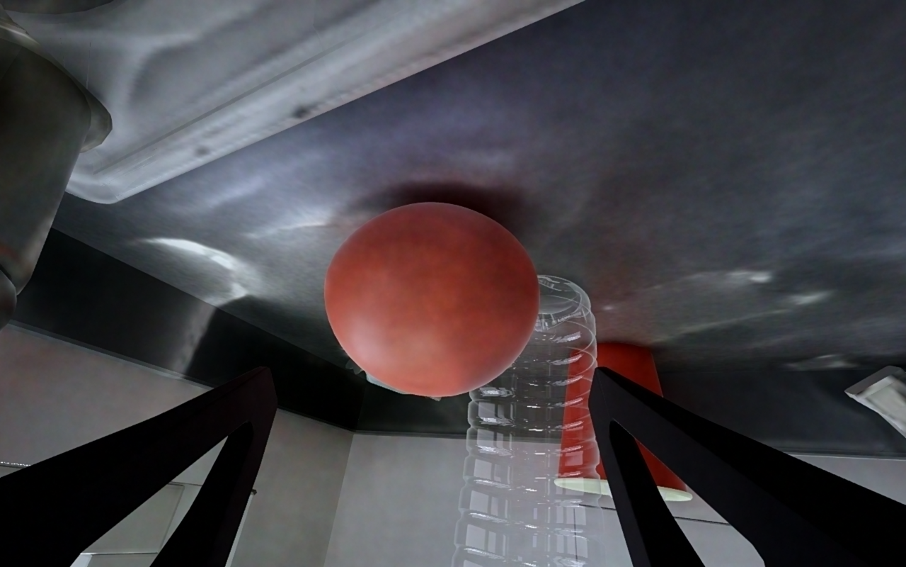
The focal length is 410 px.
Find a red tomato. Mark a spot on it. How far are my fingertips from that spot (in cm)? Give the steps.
Where the fingertips would meet: pixel (434, 385), depth ≈ 11.5 cm
Red tomato: pixel (414, 300), depth ≈ 12.3 cm
Ahead = object depth - fingertip depth = 12.3 - 11.5 = 0.8 cm
Right of the fingertips ≈ -0.6 cm
Down from the fingertips ≈ -2.3 cm
Straight-line distance = √(ahead² + right² + down²) = √(0.8² + (-0.6)² + (-2.3)²) = 2.5 cm
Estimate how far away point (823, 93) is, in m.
0.105
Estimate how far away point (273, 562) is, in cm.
32.4
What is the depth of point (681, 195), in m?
0.143
